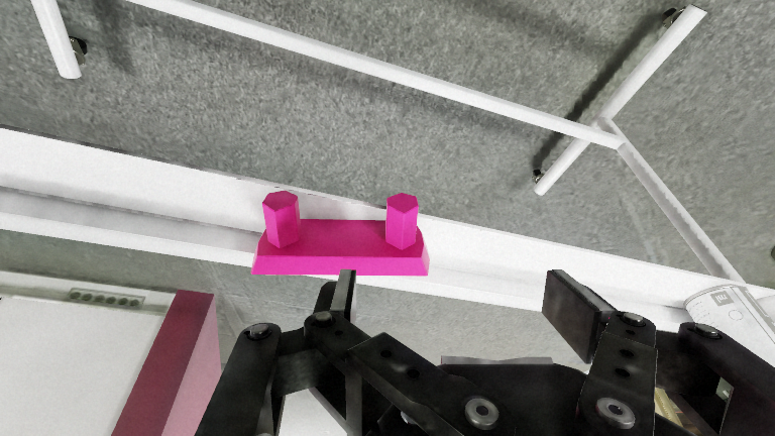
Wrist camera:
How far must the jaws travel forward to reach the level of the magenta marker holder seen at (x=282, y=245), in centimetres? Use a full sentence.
The forward distance from the fingertips along the approach axis to the magenta marker holder seen at (x=282, y=245) is 10.2 cm.
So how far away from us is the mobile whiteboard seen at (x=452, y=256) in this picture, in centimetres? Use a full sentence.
The distance from the camera to the mobile whiteboard seen at (x=452, y=256) is 36.0 cm.
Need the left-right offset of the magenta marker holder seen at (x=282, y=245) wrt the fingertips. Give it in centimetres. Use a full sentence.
The lateral move that lines the hand up with the magenta marker holder seen at (x=282, y=245) is 11.0 cm to the left.
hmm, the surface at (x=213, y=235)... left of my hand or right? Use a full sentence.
For alignment with the surface at (x=213, y=235), the direction of travel is left.
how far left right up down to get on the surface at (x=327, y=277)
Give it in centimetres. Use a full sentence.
Getting the TCP in line with the surface at (x=327, y=277) takes 8.5 cm to the left and 7.6 cm down.
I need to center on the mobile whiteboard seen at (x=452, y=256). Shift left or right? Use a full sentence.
For alignment with the mobile whiteboard seen at (x=452, y=256), the direction of travel is right.
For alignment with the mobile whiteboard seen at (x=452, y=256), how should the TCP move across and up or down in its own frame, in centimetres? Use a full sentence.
The sideways and vertical offset from the gripper's axis to the mobile whiteboard seen at (x=452, y=256) is 4.5 cm to the right and 6.2 cm down.
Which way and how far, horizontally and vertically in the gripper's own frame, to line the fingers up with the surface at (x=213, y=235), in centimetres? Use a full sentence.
Aligning the claw with the surface at (x=213, y=235) in the gripper's own frame takes 18.3 cm to the left and 2.5 cm down.
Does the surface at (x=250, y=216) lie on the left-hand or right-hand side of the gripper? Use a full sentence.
For alignment with the surface at (x=250, y=216), the direction of travel is left.
